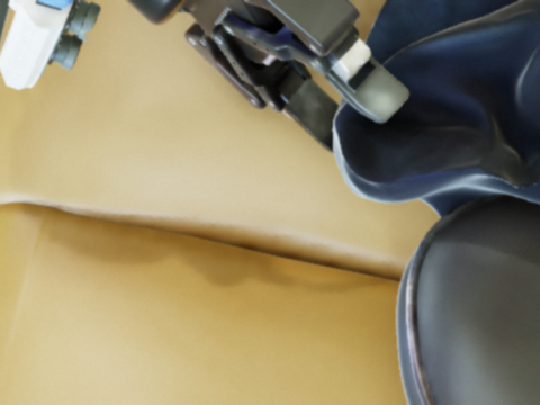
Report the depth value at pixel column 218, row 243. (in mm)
1058 millimeters
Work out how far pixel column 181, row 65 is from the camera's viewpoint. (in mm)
1056 millimeters
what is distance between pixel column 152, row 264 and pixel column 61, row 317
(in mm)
57 millimeters
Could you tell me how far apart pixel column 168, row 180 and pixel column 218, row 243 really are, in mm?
45 millimeters
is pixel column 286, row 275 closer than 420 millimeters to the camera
no
